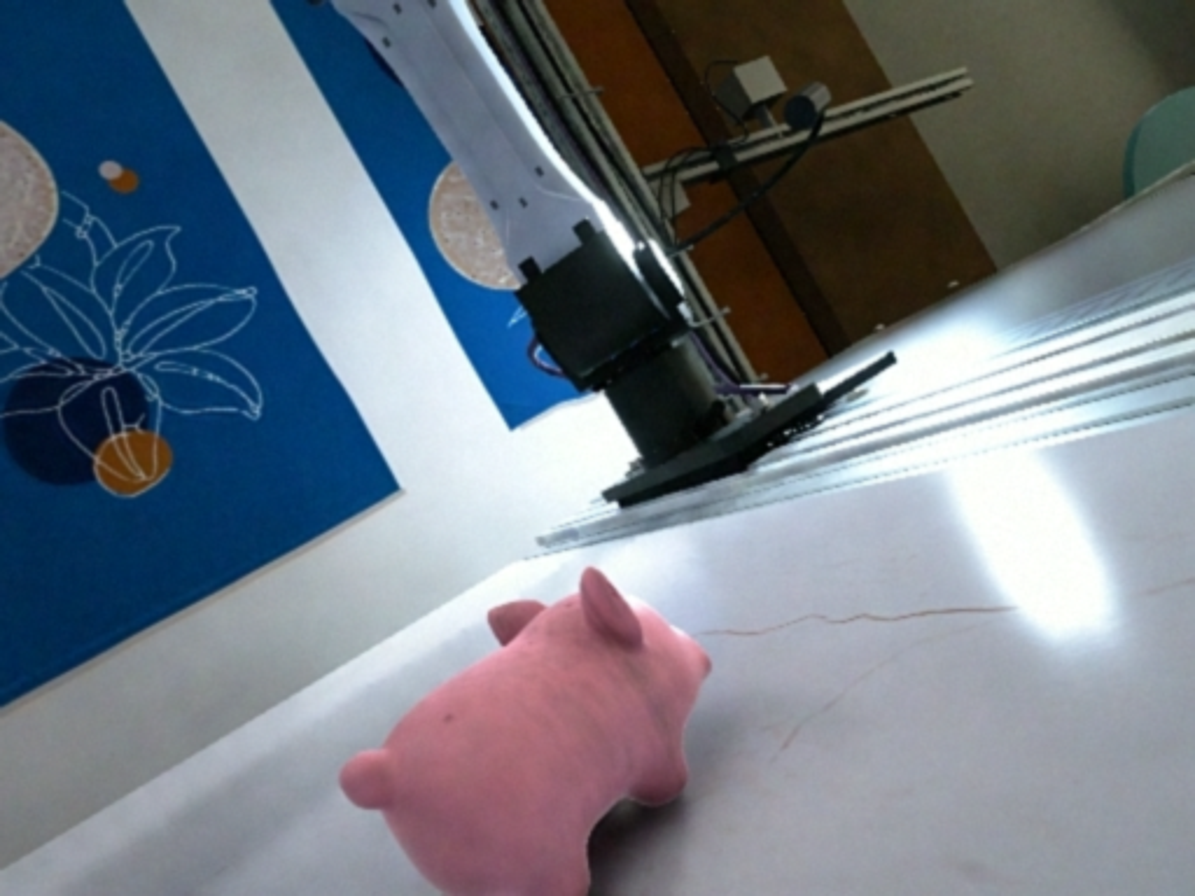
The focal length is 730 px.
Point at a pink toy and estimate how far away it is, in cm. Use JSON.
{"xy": [493, 815], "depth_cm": 7.8}
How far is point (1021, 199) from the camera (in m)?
1.25
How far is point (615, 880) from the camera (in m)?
0.09
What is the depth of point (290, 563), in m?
0.68
